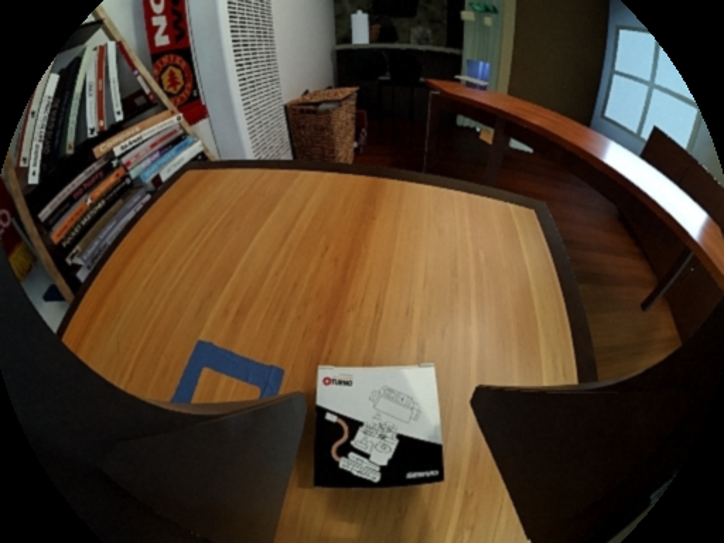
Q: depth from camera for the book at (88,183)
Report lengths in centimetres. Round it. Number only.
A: 28
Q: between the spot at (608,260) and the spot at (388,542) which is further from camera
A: spot at (608,260)
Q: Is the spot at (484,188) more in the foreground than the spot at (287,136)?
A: yep
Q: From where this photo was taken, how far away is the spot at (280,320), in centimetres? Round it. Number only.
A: 18
